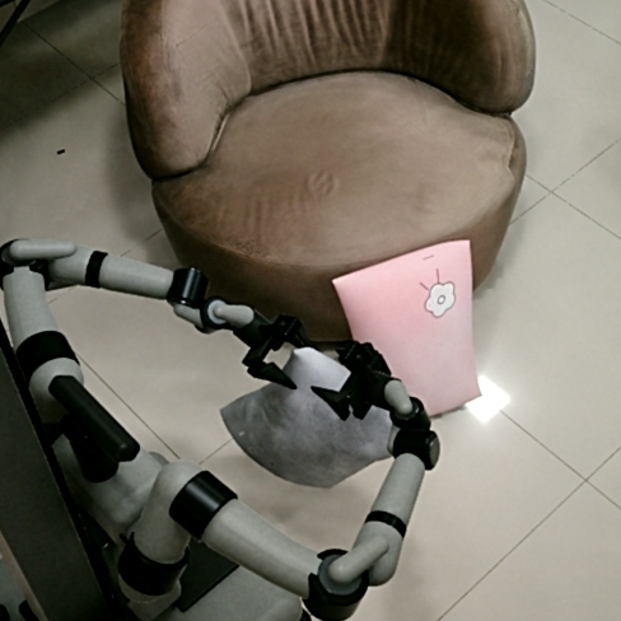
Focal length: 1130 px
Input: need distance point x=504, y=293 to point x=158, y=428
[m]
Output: 0.89
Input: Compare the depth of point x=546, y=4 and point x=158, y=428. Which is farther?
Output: point x=546, y=4
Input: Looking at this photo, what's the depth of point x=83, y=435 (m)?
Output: 1.62
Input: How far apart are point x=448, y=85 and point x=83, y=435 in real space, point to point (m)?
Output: 1.35
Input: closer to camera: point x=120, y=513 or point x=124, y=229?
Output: point x=120, y=513
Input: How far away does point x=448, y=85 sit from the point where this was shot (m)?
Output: 2.58
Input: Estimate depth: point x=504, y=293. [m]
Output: 2.73
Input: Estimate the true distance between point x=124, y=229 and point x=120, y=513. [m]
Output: 1.31
